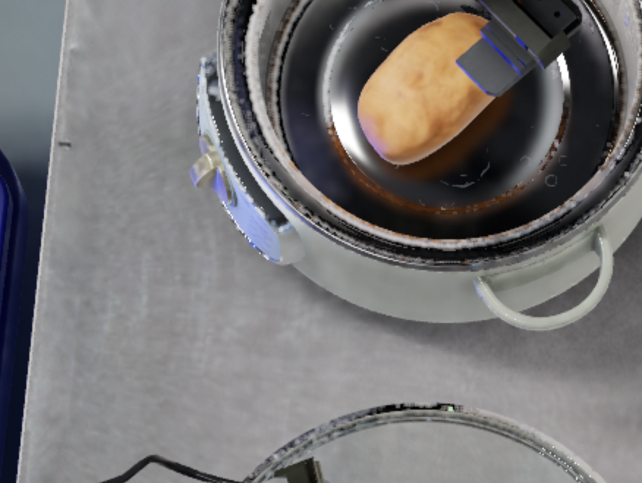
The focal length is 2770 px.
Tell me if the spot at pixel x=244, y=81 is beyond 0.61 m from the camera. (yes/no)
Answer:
Yes.
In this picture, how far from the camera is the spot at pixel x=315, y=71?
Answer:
About 1.52 m.
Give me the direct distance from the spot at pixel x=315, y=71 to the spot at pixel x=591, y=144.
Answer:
They're about 0.16 m apart.
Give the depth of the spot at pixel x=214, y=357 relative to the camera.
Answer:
1.53 m or so.
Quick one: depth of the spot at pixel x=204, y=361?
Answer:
The depth is 1.53 m.
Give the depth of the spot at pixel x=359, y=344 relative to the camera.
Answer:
1.53 m.
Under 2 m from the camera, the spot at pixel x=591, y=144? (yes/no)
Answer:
Yes.
